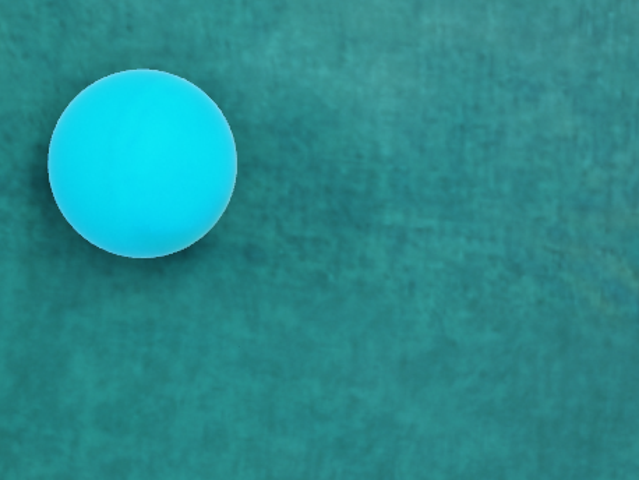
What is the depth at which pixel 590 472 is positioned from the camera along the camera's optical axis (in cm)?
78.0

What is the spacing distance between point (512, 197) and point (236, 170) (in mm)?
102

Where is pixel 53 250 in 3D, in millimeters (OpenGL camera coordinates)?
(-91, -4, -777)

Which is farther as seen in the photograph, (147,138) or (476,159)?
(476,159)

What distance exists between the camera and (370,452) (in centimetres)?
77.6

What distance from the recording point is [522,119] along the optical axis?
791 millimetres

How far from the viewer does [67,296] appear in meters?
0.776

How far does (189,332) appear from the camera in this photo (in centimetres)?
77.7

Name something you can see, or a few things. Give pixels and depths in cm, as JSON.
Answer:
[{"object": "blue ball", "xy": [154, 130], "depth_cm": 72.2}]

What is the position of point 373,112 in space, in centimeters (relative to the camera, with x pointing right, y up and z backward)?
(1.9, 4.4, -78.8)

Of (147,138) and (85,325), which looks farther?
(85,325)

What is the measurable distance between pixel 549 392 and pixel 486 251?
0.053m

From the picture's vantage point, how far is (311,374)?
30.62 inches

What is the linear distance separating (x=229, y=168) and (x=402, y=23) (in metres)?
0.093

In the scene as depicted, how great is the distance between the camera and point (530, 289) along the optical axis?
2.575ft

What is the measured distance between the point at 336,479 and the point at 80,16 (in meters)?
0.182

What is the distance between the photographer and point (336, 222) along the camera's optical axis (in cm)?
78.3
